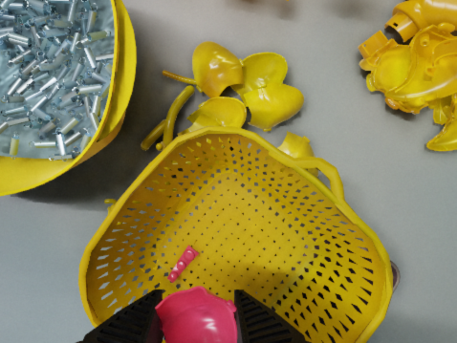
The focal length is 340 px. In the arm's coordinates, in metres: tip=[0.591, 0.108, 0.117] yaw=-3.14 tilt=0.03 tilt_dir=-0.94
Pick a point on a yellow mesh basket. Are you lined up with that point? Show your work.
Yellow mesh basket: pixel (375, 306)
Spot straight below the gripper: (206, 242)
Gap right in the image: about 0.106 m
Gap up in the image: about -0.011 m
Image right, in the arm's axes = (cos(yaw), sin(yaw)) = (cos(-3.14), sin(-3.14)) = (-1.000, -0.002)
Image up, in the arm's axes = (-sin(yaw), cos(yaw)) = (0.002, -1.000)
Move = gap right * image right + gap up * image up = 0.106 * (-1.000, -0.002) + (-0.011) * (0.002, -1.000) = (-0.106, 0.011) m
Target = tip + move = (0.591, 0.108) + (-0.106, 0.011) = (0.485, 0.119) m
Length of the move = sqrt((-0.106)^2 + 0.011^2) = 0.107 m
Lined up (within 0.02 m)? 0.107 >= 0.02, so no
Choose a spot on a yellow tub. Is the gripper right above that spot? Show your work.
Yellow tub: pixel (29, 170)
Spot straight below the gripper: (206, 242)
Gap right in the image: about -0.114 m
Gap up in the image: about 0.068 m
Image right, in the arm's axes = (cos(yaw), sin(yaw)) = (cos(-3.14), sin(-3.14)) = (-1.000, -0.002)
Image up, in the arm's axes = (-sin(yaw), cos(yaw)) = (0.002, -1.000)
Move = gap right * image right + gap up * image up = -0.114 * (-1.000, -0.002) + 0.068 * (0.002, -1.000) = (0.114, -0.068) m
Target = tip + move = (0.591, 0.108) + (0.114, -0.068) = (0.705, 0.040) m
Length of the move = sqrt(0.114^2 + (-0.068)^2) = 0.133 m
Lined up (within 0.02 m)? 0.133 >= 0.02, so no
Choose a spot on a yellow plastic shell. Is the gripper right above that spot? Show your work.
Yellow plastic shell: pixel (261, 100)
Spot straight below the gripper: (206, 242)
Gap right in the image: about 0.041 m
Gap up in the image: about 0.117 m
Image right, in the arm's axes = (cos(yaw), sin(yaw)) = (cos(-3.14), sin(-3.14)) = (-1.000, -0.002)
Image up, in the arm's axes = (-sin(yaw), cos(yaw)) = (0.002, -1.000)
Move = gap right * image right + gap up * image up = 0.041 * (-1.000, -0.002) + 0.117 * (0.002, -1.000) = (-0.041, -0.117) m
Target = tip + move = (0.591, 0.108) + (-0.041, -0.117) = (0.550, -0.009) m
Length of the move = sqrt((-0.041)^2 + (-0.117)^2) = 0.124 m
Lined up (within 0.02 m)? 0.124 >= 0.02, so no
